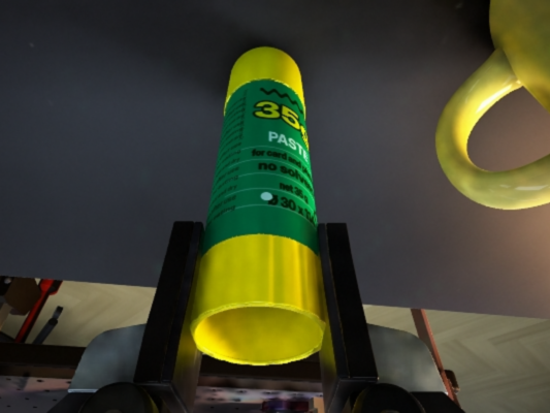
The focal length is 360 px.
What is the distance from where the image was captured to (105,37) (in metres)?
0.144

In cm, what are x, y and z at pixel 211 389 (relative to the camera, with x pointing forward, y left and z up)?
(39.5, 7.0, -19.9)

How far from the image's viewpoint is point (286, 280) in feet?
0.231

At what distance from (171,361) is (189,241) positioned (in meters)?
0.027

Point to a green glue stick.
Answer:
(277, 245)

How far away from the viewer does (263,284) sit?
0.225 ft

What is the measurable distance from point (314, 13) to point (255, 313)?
0.367 ft

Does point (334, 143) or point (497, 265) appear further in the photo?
point (497, 265)

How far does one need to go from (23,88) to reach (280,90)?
118mm

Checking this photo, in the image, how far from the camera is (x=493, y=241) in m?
0.232

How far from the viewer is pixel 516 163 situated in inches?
7.42

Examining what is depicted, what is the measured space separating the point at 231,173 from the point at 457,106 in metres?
0.093

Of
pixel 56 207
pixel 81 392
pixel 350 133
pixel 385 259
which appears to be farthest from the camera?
pixel 385 259

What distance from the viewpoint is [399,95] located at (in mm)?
162

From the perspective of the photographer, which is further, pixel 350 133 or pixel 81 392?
pixel 350 133

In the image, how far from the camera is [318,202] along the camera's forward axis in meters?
0.208

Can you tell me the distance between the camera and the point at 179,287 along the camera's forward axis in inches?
2.88

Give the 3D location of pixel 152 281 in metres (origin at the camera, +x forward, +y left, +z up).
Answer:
(0.264, 0.089, -0.054)
